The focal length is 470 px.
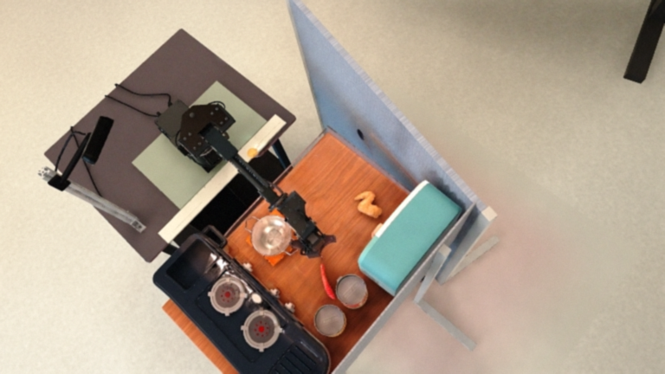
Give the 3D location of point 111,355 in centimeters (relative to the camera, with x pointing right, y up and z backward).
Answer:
(-83.3, -63.4, -175.7)

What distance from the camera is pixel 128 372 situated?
1729mm

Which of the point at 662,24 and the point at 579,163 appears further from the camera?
the point at 662,24

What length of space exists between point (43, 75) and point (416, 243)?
213.3 cm

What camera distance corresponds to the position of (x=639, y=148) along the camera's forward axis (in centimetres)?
180.7

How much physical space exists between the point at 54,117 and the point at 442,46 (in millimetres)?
1797

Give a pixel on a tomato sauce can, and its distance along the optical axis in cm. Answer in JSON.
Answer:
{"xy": [352, 286], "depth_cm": 100.2}

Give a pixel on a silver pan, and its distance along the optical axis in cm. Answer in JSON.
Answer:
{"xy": [271, 239], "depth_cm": 112.6}

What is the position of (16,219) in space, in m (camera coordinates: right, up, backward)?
(-1.354, -0.139, -1.997)

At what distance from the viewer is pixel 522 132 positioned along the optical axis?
188.1 centimetres

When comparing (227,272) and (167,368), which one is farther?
(167,368)

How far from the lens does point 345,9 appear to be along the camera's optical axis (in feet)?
7.170

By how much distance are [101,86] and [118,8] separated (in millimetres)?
450

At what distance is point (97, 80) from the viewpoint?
7.218 feet

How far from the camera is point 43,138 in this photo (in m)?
2.122

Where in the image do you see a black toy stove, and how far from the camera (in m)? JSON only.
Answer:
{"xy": [257, 332], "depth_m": 1.017}

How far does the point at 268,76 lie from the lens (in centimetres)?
210.4

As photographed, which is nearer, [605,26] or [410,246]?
[410,246]

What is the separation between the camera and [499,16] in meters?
2.081

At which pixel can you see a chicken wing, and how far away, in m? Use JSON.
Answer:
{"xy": [368, 195], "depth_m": 1.129}

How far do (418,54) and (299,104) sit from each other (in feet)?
1.877
